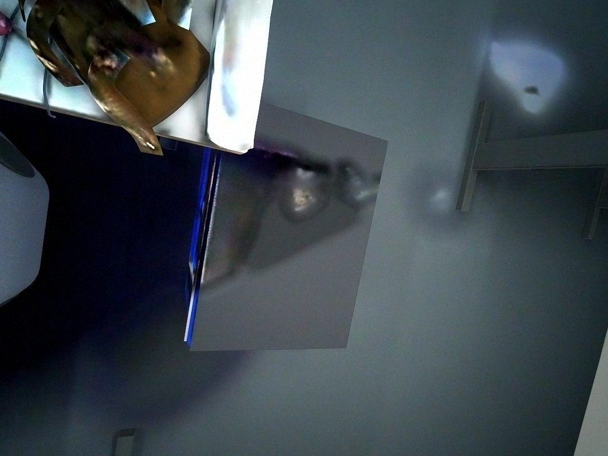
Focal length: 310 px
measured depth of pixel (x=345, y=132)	79.8 centimeters
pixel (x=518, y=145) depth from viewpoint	125.3 centimeters
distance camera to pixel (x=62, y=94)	31.8 centimeters
